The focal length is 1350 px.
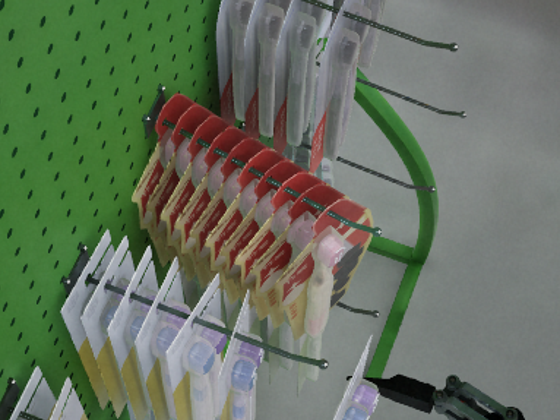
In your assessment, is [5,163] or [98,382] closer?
[5,163]

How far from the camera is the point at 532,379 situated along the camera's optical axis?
1651mm

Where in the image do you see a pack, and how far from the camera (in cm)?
(303, 32), 97.0 cm

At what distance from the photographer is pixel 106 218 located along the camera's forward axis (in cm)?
89.9

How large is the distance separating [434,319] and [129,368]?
0.803 metres

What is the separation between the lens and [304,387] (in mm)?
1647

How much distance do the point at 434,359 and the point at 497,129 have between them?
0.336 m

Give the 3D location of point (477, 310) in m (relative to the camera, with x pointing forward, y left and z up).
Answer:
(1.689, -0.248, -0.127)

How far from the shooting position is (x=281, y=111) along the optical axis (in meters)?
1.064

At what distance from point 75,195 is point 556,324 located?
99.6 centimetres

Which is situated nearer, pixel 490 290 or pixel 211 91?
pixel 211 91

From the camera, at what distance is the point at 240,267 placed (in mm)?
1002

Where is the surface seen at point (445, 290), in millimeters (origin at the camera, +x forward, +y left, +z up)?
(1700, -209, -102)

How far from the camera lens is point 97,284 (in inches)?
34.35

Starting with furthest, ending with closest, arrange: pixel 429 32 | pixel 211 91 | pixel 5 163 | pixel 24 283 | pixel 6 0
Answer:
pixel 429 32 → pixel 211 91 → pixel 24 283 → pixel 5 163 → pixel 6 0

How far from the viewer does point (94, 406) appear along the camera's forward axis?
105.4 centimetres

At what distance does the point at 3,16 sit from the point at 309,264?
0.394 m

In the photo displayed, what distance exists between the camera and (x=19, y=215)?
0.734 metres
